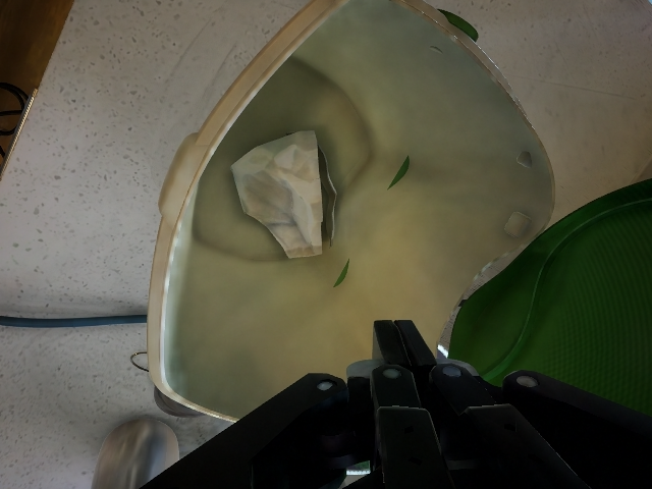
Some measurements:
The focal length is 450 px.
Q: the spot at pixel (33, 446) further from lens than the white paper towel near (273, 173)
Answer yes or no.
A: yes
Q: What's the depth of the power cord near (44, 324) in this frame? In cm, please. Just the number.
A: 41.1
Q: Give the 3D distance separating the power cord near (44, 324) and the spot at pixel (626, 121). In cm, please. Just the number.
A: 67.6
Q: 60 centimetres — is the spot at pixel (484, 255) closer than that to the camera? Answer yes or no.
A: yes
